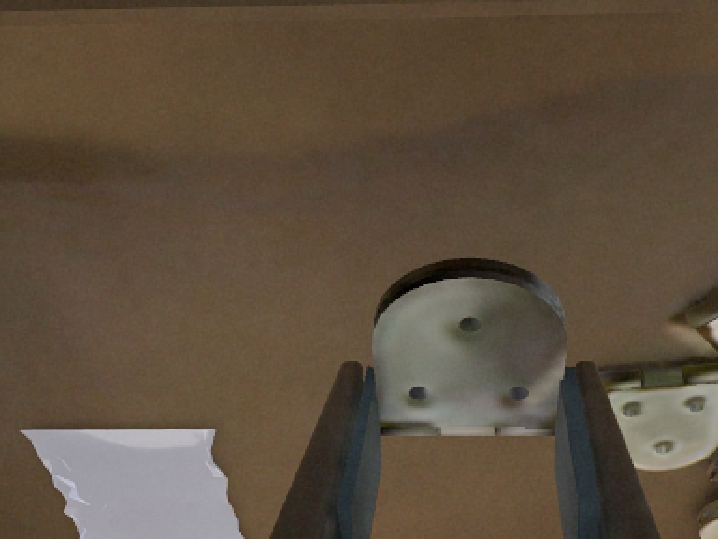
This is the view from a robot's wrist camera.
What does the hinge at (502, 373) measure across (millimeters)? 32 mm
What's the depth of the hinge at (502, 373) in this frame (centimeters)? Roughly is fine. 18 cm
